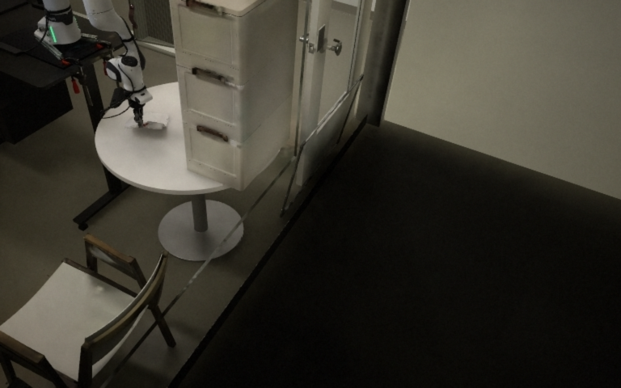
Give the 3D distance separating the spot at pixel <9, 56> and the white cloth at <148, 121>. Around 0.73 m
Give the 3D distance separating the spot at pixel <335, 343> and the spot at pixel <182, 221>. Around 1.18 m
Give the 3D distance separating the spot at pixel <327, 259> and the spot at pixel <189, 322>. Around 0.85 m
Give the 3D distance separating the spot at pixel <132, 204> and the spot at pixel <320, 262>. Around 1.22 m
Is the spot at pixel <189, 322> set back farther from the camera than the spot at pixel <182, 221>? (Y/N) N
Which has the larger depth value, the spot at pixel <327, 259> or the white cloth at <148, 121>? The spot at pixel <327, 259>
